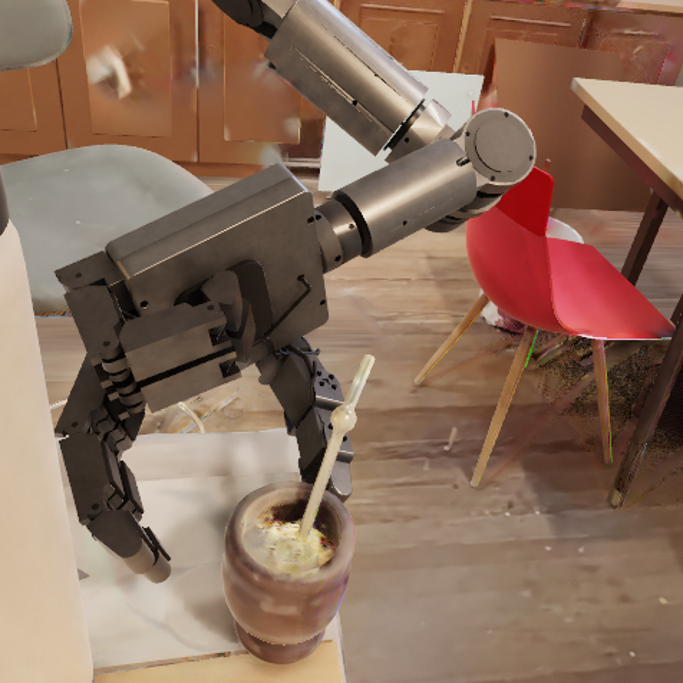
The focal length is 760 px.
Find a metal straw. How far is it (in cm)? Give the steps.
Location: (340, 415)
Edges: (302, 542), (364, 354)
Span in the image = √((364 − 302)² + (542 − 354)²) = 198 px
True span ≈ 11.1 cm
Depth = focal length × true span / span in the image = 760 × 11.1 / 198 = 42.6 cm
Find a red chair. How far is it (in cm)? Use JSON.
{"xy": [573, 276], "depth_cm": 186.3}
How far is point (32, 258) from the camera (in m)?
1.040
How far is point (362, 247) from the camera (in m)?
0.524
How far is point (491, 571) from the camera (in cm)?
161.3
